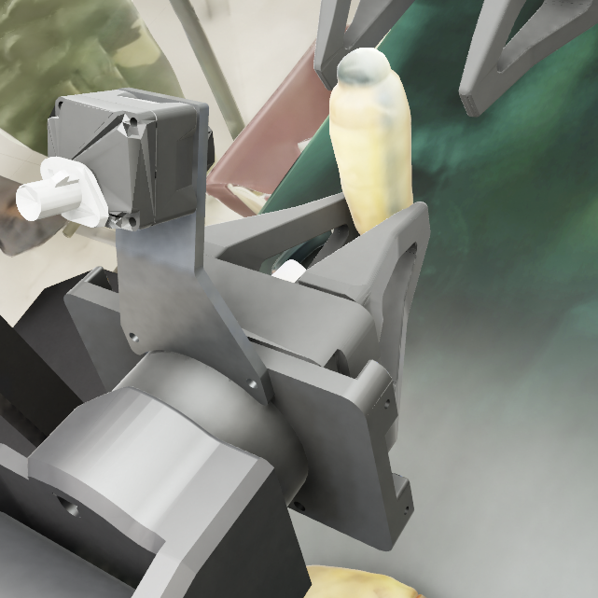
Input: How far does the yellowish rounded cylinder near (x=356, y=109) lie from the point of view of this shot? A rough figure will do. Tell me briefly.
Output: It's about 11 inches away.
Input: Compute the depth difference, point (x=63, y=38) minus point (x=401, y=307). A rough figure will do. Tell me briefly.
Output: Point (x=63, y=38) sits 33 inches further back.
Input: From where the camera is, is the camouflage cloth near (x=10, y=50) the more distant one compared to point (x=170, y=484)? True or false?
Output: true
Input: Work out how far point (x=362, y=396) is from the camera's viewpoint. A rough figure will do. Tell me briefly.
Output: 8 inches or so.
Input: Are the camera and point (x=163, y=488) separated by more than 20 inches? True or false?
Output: false
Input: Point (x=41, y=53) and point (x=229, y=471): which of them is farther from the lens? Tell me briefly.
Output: Point (x=41, y=53) is further away.
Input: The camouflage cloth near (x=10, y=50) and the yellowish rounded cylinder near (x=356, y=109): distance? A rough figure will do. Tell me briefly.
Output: 35 inches or so.
